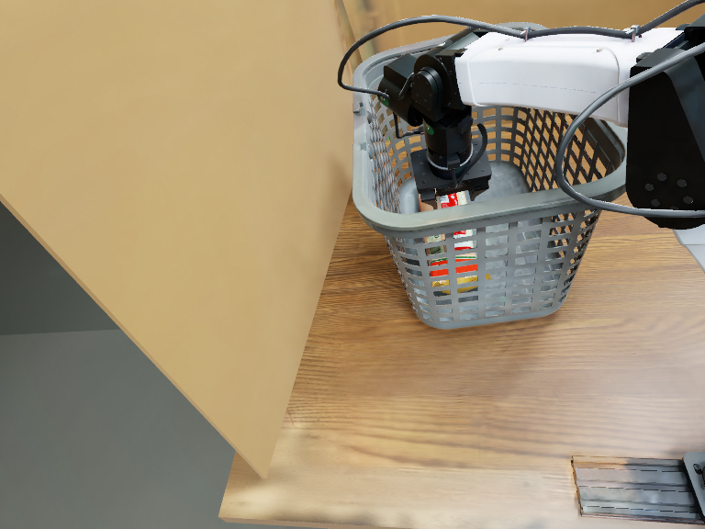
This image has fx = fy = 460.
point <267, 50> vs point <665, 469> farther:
point <267, 50>
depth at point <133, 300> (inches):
15.0
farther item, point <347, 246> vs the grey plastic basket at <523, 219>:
point <347, 246>
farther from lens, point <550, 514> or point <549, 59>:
point <550, 514>
